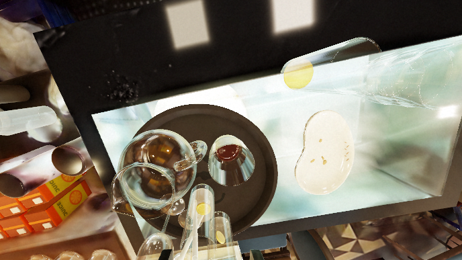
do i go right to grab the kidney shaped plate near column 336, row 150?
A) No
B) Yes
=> B
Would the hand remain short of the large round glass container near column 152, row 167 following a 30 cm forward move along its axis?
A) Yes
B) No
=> B
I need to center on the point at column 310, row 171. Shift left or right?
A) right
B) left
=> A
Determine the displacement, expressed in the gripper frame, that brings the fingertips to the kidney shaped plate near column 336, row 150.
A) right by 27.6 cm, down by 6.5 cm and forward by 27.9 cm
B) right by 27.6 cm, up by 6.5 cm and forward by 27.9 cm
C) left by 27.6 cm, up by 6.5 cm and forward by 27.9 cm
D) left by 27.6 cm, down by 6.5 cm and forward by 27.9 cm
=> B
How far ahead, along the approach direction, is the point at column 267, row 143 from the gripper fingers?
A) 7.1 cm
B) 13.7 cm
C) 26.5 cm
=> C
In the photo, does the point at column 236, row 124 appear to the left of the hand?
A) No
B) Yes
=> A
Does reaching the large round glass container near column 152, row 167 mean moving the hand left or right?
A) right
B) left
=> B
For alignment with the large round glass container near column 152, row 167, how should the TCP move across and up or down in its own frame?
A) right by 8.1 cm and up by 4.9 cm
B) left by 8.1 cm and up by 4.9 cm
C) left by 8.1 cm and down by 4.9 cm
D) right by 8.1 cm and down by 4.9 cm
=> B
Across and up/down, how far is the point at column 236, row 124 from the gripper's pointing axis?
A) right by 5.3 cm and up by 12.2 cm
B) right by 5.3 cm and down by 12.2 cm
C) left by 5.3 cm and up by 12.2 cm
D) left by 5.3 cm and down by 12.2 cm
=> A
